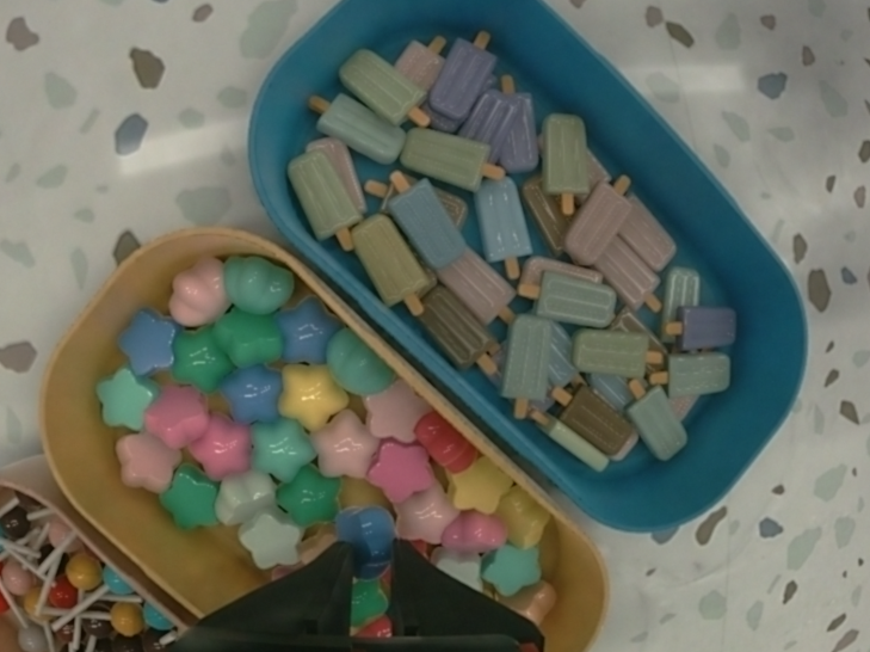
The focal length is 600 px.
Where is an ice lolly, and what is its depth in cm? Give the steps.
Pixel: (343, 211)
Opposite edges: (303, 154), (350, 249)
Size in pixels = √((350 − 303)² + (249 − 154)²) = 106 px
True size ≈ 3.4 cm
Depth = focal length × true size / size in pixels = 600 × 3.4 / 106 = 19.2 cm
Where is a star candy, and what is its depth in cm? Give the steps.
Pixel: (347, 450)
Opposite edges: (321, 427), (366, 470)
Size in pixels = √((366 − 321)² + (470 − 427)²) = 62 px
True size ≈ 2.0 cm
Depth = focal length × true size / size in pixels = 600 × 2.0 / 62 = 19.4 cm
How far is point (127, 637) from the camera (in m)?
0.20
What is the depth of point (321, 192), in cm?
18.4
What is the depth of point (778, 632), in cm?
22.3
